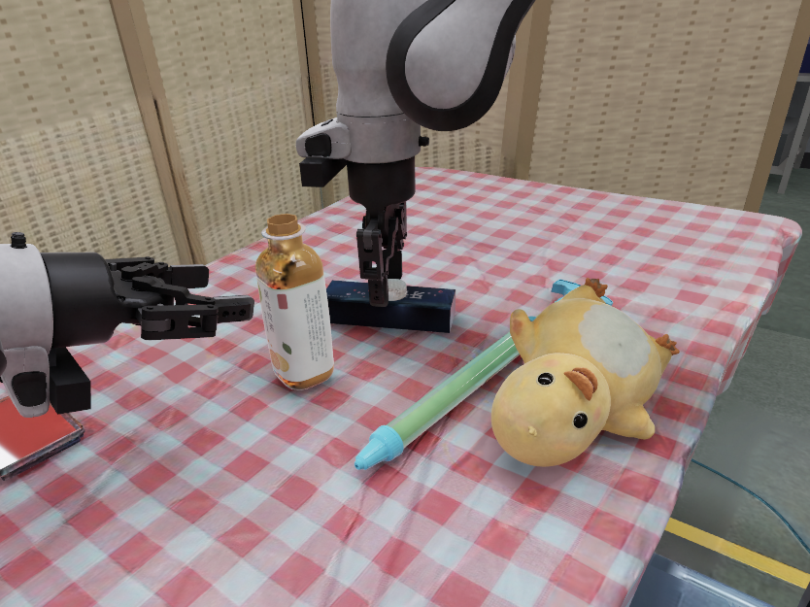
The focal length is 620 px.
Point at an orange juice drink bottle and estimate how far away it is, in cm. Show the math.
Pixel: (283, 271)
Edge pixels: (281, 214), (306, 389)
Span in the image = sqrt((306 - 281)^2 + (389 - 214)^2) = 177 px
True span: about 18.1 cm
Distance = focal length * true span / span in the image = 620 * 18.1 / 177 = 63.4 cm
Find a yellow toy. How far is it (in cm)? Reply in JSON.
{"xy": [576, 393], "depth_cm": 49.8}
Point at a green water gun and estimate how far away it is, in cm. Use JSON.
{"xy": [485, 367], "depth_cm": 64.4}
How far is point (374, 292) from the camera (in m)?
0.723
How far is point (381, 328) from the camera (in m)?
0.775
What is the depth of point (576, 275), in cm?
86.0
